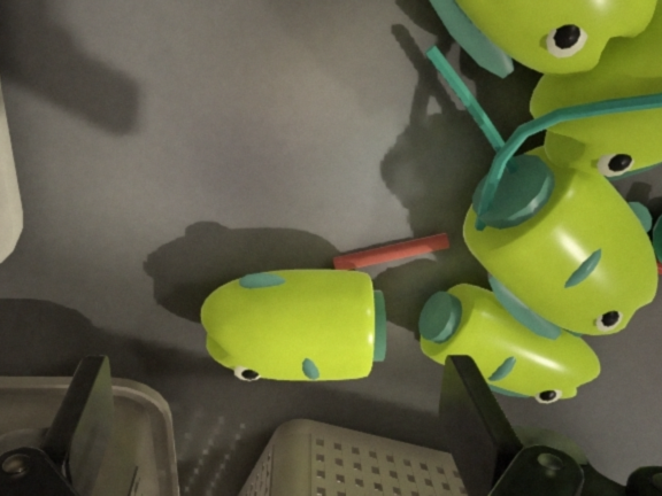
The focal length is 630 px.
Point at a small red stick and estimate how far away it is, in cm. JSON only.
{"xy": [422, 248], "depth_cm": 24.2}
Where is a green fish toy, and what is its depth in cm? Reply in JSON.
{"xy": [305, 327], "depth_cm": 22.5}
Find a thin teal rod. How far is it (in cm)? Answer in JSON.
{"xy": [471, 105], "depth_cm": 19.8}
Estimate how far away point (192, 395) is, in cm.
29.7
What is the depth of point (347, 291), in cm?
22.6
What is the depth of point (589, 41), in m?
0.169
